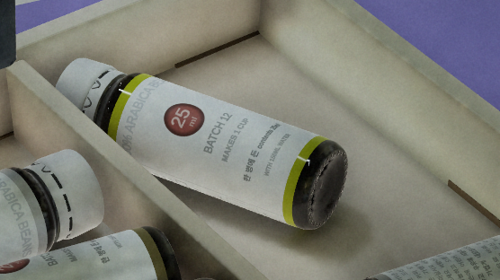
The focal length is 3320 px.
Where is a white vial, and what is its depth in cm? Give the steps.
Pixel: (137, 118)
Opposite edges: (99, 106), (341, 193)
Size in pixels = sqrt((341 - 99)^2 + (193 - 106)^2) = 257 px
Real size: about 6.7 cm
Distance from the camera = focal length * real size / size in pixels = 3320 * 6.7 / 257 = 86.6 cm
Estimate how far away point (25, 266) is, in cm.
80.6
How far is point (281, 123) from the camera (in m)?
0.85
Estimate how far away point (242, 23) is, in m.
0.91
